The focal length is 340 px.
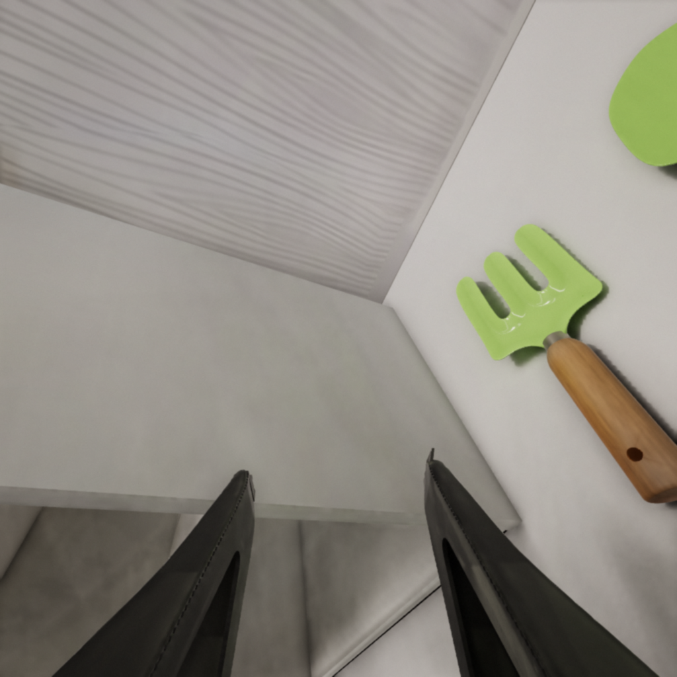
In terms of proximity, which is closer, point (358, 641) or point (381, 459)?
point (381, 459)

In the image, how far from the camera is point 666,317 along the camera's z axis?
0.16 m

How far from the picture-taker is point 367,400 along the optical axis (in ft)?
0.76

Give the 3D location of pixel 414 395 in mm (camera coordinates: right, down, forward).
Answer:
(59, 44, 260)

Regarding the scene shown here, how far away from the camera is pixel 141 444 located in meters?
0.14

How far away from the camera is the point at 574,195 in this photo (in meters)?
0.22

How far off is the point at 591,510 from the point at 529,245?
0.16m

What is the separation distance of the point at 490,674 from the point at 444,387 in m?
0.22

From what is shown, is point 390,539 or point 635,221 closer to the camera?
point 635,221

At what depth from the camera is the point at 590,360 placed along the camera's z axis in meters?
0.17

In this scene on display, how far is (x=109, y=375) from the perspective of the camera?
0.16 metres

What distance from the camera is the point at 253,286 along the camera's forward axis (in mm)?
302

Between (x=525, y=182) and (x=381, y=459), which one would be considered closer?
(x=381, y=459)

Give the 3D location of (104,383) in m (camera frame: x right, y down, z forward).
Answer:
(-0.111, 0.021, 0.159)

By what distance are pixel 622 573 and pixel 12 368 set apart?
0.934 feet

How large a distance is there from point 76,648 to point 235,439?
318 millimetres

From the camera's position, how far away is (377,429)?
211 mm
